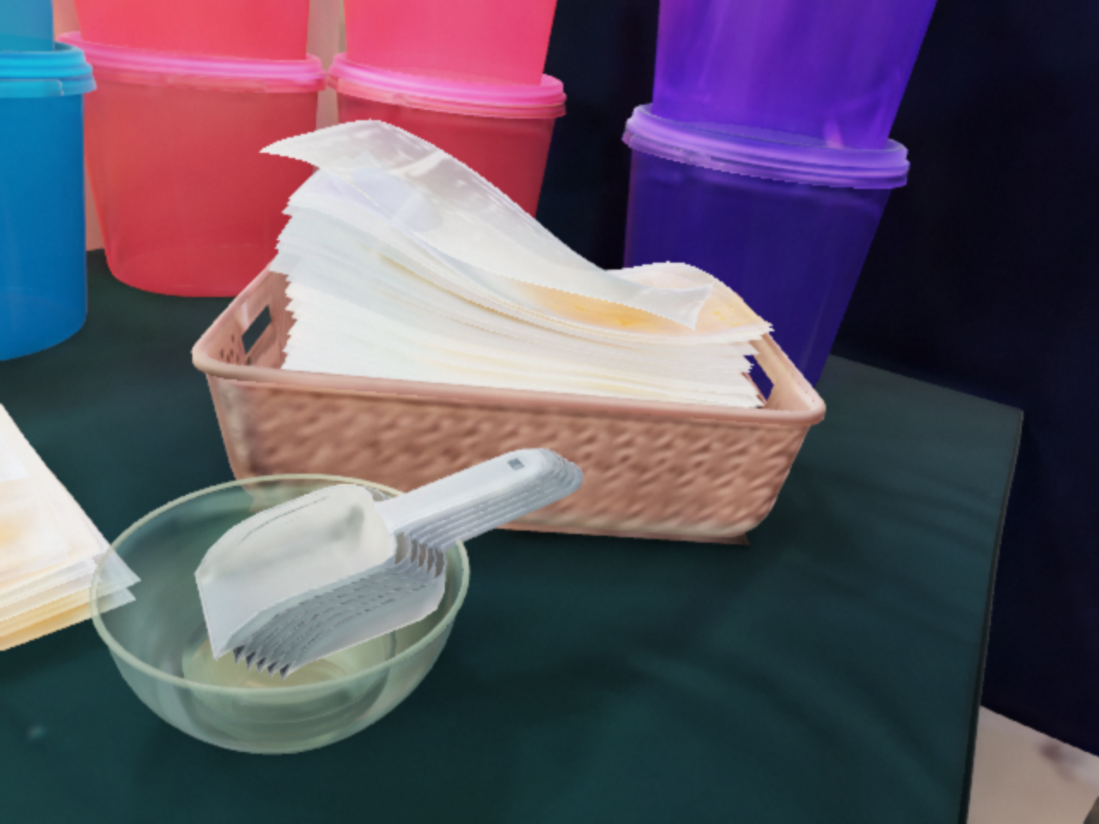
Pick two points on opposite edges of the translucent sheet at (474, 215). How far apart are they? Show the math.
Actual span ≈ 23.2 cm
Edges: (307, 133), (695, 324)
Span in the image = √((695 − 307)² + (324 − 133)²) = 432 px
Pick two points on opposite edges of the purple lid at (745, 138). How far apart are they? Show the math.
Actual span ≈ 20.1 cm
Edges: (627, 121), (909, 163)
Span in the image = √((909 − 627)² + (163 − 121)²) = 285 px
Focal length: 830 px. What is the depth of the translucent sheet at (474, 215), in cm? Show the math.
Depth = focal length × actual span / span in the image = 830 × 23.2 / 432 = 44.6 cm
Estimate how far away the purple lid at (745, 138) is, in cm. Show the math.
Depth = focal length × actual span / span in the image = 830 × 20.1 / 285 = 58.5 cm
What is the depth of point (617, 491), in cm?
42.4
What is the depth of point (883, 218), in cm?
70.9
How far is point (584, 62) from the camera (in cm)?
81.5
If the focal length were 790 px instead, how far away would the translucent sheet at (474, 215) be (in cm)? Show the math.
Depth = focal length × actual span / span in the image = 790 × 23.2 / 432 = 42.4 cm
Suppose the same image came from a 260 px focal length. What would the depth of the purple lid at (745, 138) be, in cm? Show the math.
Depth = focal length × actual span / span in the image = 260 × 20.1 / 285 = 18.3 cm
